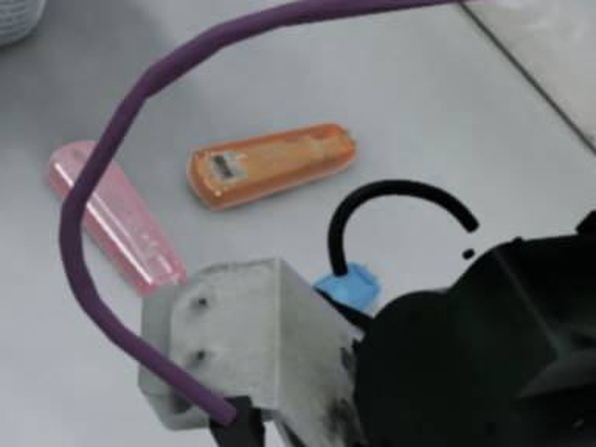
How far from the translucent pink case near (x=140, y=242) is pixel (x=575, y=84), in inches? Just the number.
11.0
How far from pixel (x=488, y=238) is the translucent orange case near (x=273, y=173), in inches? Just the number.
4.5
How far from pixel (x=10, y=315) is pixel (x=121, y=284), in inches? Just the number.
2.1
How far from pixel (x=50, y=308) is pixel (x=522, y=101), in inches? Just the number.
11.7
